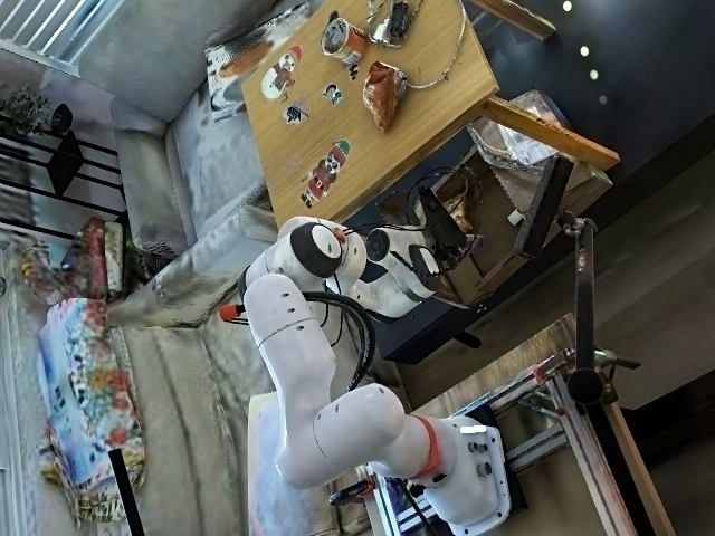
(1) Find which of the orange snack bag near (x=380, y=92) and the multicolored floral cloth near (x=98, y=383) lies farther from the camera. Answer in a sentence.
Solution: Of the pair the orange snack bag near (x=380, y=92) and the multicolored floral cloth near (x=98, y=383), the one farther out is the multicolored floral cloth.
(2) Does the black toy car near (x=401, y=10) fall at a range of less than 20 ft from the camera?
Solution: yes
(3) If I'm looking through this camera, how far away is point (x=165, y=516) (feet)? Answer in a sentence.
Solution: Along the camera's viewing axis, point (x=165, y=516) is 9.1 ft out.
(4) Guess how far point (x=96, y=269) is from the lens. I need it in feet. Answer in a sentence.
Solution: From where the picture was taken, point (x=96, y=269) is about 10.7 ft away.
